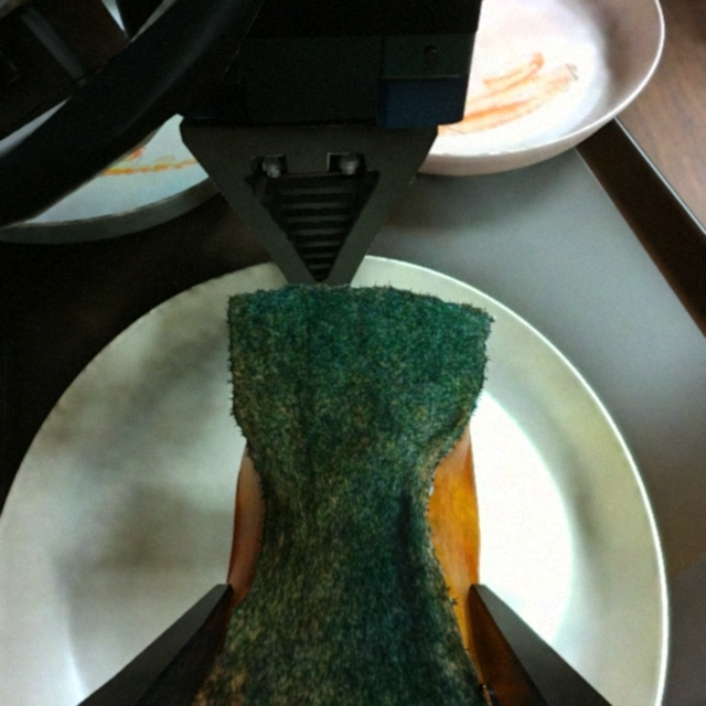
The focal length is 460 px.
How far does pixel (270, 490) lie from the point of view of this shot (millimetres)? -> 85 millimetres from the camera.
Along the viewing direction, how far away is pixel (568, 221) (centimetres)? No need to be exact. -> It's 21 centimetres away.
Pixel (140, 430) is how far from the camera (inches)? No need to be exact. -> 6 inches from the camera.
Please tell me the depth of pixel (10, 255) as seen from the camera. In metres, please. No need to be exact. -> Roughly 0.19 metres.
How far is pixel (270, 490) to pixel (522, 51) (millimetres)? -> I get 261 millimetres.
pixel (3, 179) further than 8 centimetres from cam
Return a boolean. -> False
